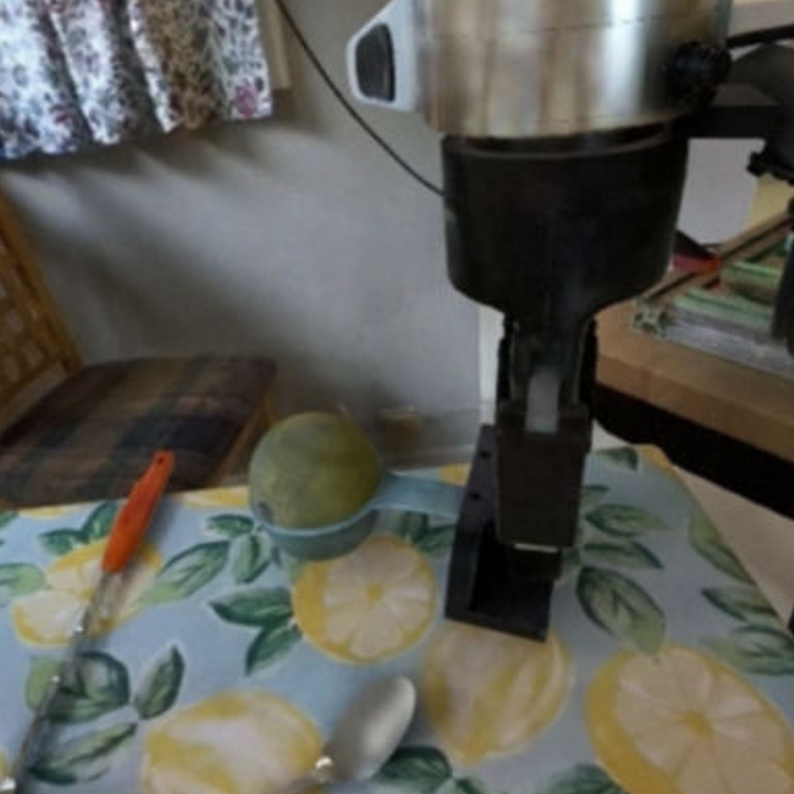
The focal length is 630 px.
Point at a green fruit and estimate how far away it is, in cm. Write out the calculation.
Position in the image: (298, 468)
Opposite edges: (248, 470), (382, 470)
Apparent size = 382 - 248 = 134 px
Actual size ~ 6.4 cm
Distance = focal length * actual size / apparent size = 630 * 6.4 / 134 = 30.1 cm
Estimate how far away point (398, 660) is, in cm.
28.9
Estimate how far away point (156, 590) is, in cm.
34.2
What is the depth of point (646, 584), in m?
0.310
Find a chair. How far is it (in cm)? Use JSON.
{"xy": [106, 447], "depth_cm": 100.4}
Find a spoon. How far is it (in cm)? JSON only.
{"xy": [367, 714], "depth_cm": 26.0}
